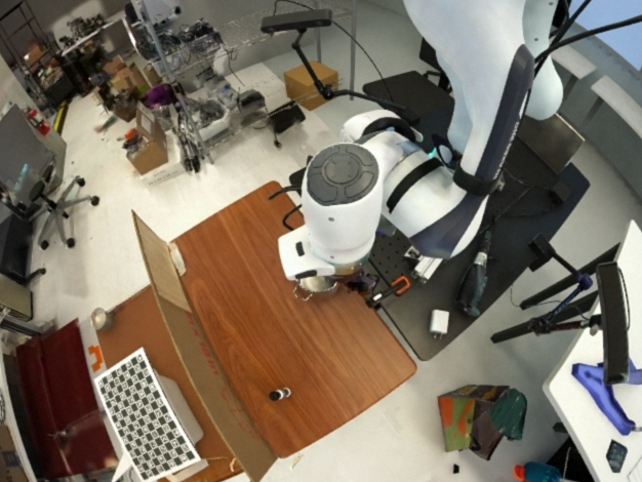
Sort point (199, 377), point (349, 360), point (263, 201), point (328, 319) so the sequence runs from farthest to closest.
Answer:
point (263, 201)
point (328, 319)
point (349, 360)
point (199, 377)

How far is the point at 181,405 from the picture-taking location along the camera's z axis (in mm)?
577

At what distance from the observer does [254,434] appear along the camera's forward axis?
473 millimetres

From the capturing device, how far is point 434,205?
0.282 m

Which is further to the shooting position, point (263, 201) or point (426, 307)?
point (263, 201)

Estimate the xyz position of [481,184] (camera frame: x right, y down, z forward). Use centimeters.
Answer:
(14.7, -5.2, 23.2)

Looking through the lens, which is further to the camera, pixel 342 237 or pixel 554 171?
pixel 554 171

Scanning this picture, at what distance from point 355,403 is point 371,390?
0.043 meters

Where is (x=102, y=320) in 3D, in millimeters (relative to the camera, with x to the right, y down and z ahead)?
(-656, 239, 666)

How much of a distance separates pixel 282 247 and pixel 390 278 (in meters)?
0.325

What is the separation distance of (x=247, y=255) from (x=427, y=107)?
1274 mm

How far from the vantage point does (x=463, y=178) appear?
9.58 inches

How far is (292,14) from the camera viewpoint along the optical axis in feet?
1.706

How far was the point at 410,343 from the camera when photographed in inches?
22.80

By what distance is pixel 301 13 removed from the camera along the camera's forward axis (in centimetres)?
51.5

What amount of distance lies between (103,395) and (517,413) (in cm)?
121.0

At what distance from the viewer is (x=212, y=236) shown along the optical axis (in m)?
0.698
